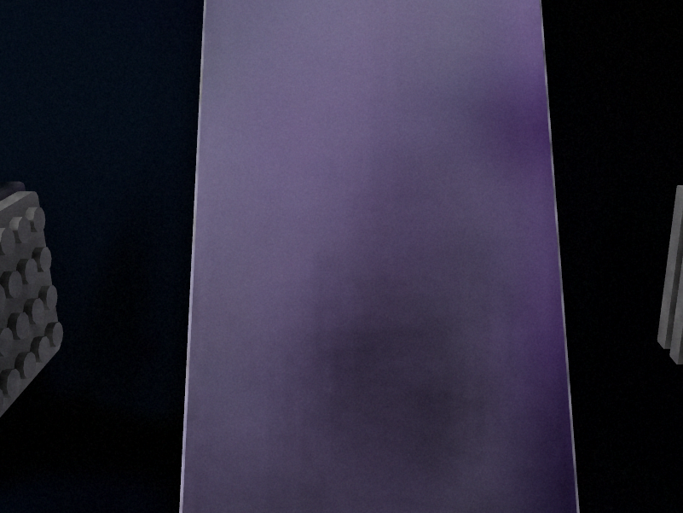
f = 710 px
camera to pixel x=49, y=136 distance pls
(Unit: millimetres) 137 millimetres.
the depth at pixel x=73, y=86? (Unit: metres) 0.139 metres.
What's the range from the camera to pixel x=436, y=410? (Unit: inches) 4.4 inches.
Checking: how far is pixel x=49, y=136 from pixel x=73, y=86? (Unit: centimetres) 1.1 centimetres.
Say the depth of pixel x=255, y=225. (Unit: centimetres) 11.9 centimetres.
